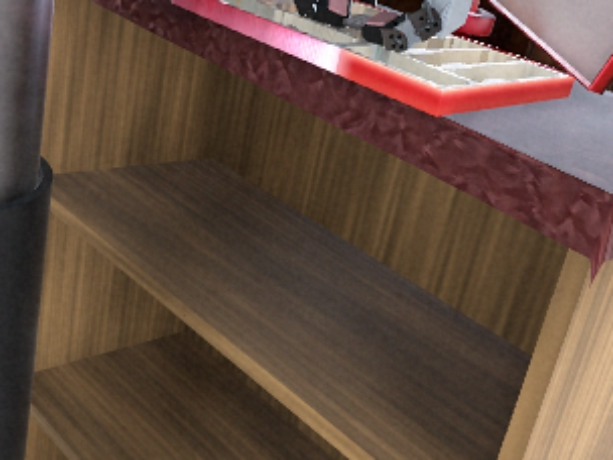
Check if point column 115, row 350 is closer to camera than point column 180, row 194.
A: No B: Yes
A
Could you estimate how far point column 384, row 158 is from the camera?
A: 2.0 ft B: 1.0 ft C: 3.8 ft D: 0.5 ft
C
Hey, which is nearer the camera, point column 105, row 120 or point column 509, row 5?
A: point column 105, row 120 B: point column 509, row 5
B
